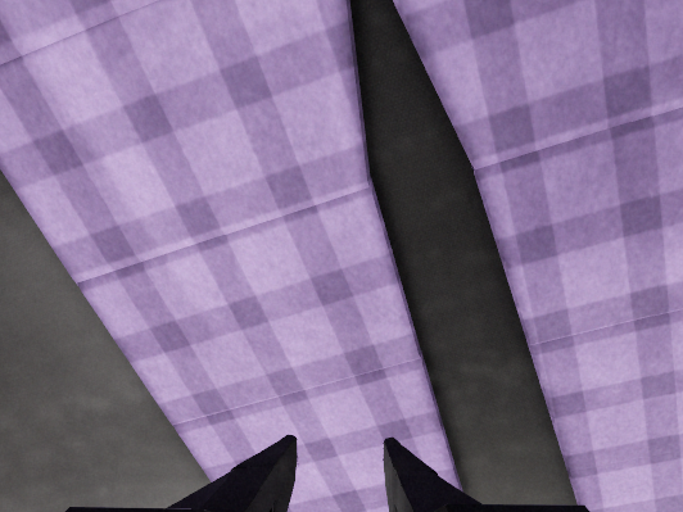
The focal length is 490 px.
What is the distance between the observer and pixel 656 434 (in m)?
0.227

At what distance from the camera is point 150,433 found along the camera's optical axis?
25.7 cm

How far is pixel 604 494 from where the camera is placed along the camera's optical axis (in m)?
0.246

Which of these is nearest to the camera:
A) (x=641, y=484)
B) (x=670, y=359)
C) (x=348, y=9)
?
(x=348, y=9)

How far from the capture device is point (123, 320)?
223mm

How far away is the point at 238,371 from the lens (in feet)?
0.755

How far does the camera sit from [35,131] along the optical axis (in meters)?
0.191

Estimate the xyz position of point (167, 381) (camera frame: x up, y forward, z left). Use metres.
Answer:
(-0.061, 0.236, 0.084)

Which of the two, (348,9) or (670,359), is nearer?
(348,9)

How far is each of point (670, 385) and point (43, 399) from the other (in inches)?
12.05

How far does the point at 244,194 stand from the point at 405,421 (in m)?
0.133

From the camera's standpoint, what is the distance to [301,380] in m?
0.230

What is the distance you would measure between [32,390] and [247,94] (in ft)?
0.625

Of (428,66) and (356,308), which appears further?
(356,308)

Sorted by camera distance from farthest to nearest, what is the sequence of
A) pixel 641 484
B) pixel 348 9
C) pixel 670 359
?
pixel 641 484 > pixel 670 359 > pixel 348 9

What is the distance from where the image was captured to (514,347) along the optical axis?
22.0 centimetres

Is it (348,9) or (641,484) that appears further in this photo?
(641,484)

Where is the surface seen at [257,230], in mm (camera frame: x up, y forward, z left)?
(10, 201, 34)

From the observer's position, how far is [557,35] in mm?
164

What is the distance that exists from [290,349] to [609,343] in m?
0.142

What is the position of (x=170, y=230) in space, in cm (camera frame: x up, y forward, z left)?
(1.0, 20.3, 7.0)

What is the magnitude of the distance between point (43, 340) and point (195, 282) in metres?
0.089

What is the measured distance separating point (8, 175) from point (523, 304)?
0.216m
